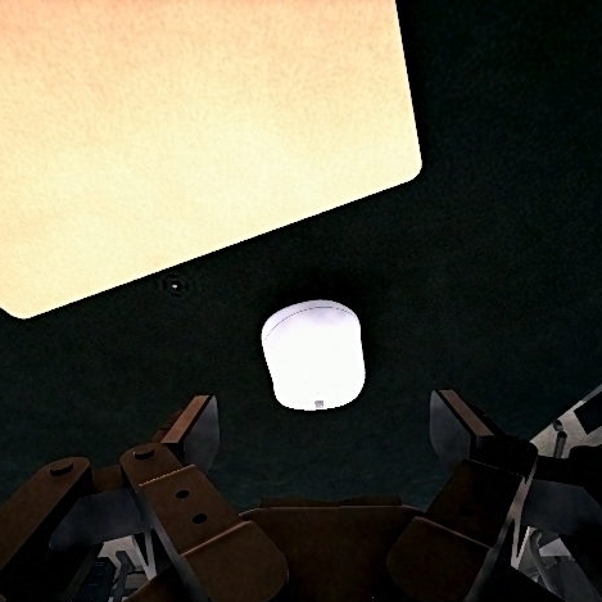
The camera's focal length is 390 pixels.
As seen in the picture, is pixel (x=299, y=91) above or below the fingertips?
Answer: above
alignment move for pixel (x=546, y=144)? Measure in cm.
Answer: right 9.2, up 10.4
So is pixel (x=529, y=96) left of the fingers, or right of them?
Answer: right
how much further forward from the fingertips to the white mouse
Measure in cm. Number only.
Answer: 5.8
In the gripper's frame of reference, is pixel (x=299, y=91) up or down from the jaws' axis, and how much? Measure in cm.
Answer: up 11.6
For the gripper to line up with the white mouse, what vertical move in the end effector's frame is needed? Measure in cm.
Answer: up 0.8
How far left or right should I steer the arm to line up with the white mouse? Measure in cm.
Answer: left 1.2
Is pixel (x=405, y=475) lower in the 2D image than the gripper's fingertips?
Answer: yes
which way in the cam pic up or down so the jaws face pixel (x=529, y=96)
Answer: up
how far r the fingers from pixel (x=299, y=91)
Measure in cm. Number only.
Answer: 11.7
